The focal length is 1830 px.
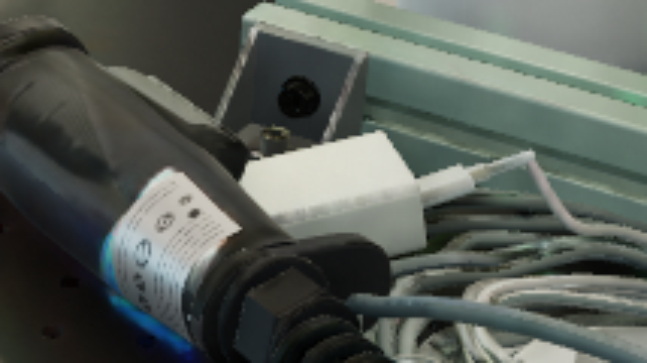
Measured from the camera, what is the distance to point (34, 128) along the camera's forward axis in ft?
1.674

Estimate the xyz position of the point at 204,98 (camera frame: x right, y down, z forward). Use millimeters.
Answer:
(-43, -30, 662)

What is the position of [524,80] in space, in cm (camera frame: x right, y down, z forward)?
(6.3, -3.2, 57.5)

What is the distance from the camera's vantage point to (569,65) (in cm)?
58.9

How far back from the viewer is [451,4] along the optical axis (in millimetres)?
638

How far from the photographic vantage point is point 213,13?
728 mm

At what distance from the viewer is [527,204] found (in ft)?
1.847

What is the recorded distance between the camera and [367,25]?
0.608m

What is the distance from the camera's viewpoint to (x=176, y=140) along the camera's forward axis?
1.605 feet

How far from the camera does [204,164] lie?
0.475 meters

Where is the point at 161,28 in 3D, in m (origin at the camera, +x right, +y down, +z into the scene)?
(-0.062, -0.059, 0.710)

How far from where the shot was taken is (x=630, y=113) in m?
0.561
